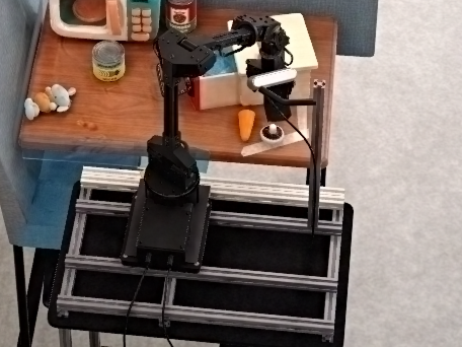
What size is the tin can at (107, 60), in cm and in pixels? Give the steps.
Actual span: about 8.3 cm
Opposite edges: (107, 40), (109, 82)
Span in the image = sqrt((109 - 107)^2 + (82 - 40)^2) = 42 px
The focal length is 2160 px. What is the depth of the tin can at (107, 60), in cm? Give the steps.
Distance from the camera = focal length * actual span / span in the image = 2160 * 8.3 / 42 = 426.9 cm
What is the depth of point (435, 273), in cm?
474.7
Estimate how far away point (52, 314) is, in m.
3.904
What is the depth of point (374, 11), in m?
4.401
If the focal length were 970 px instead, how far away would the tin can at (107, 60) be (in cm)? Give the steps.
Distance from the camera = focal length * actual span / span in the image = 970 * 8.3 / 42 = 191.7 cm
